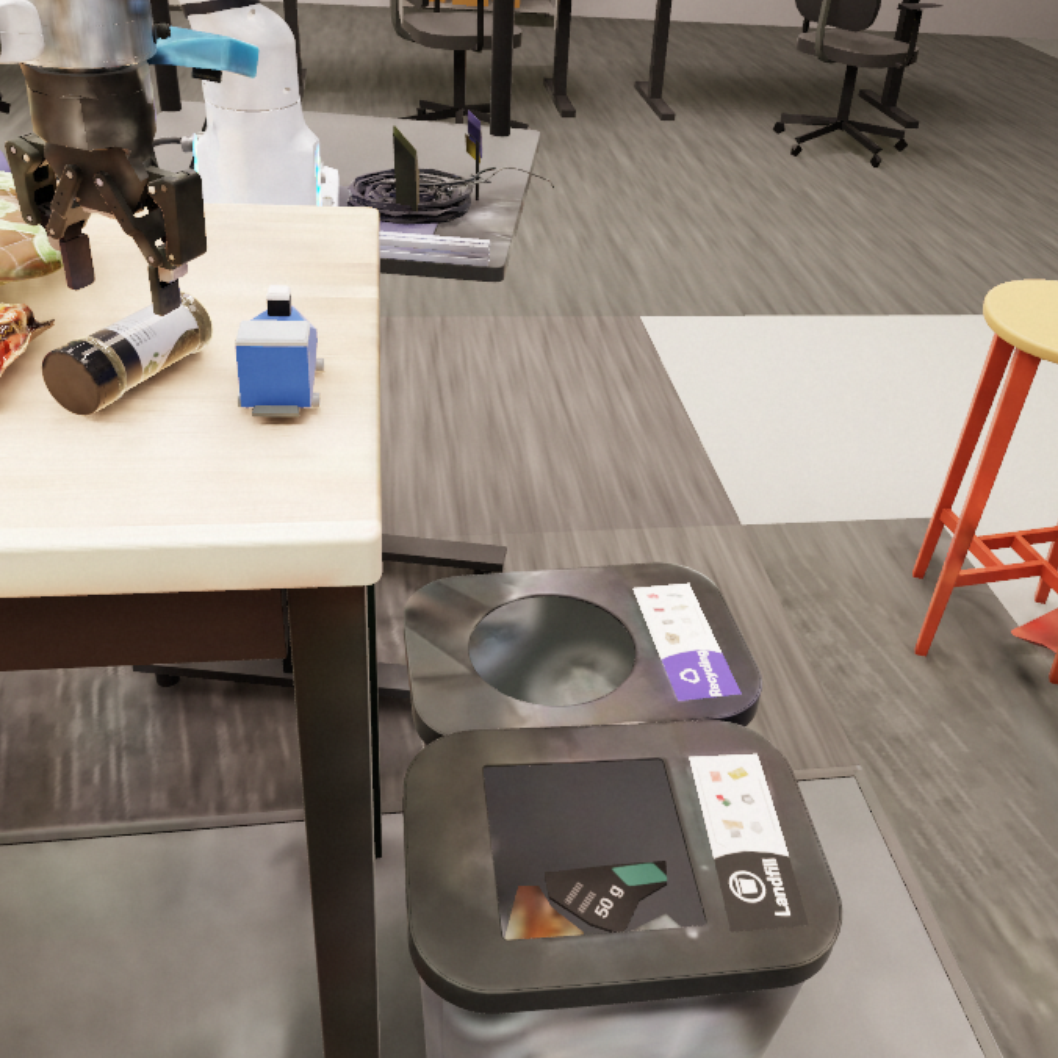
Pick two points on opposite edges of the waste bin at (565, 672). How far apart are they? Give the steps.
Actual size ≈ 40.0 cm
Edges: (406, 663), (744, 640)
Size in pixels = √((744 − 406)² + (663 − 640)²) = 339 px
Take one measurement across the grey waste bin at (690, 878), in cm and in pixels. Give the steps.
Actual size ≈ 38.1 cm
Edges: (419, 978), (840, 927)
Size in pixels = √((840 − 419)² + (978 − 927)²) = 424 px
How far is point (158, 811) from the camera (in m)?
1.691
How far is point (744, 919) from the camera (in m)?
0.992
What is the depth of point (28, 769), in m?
1.741
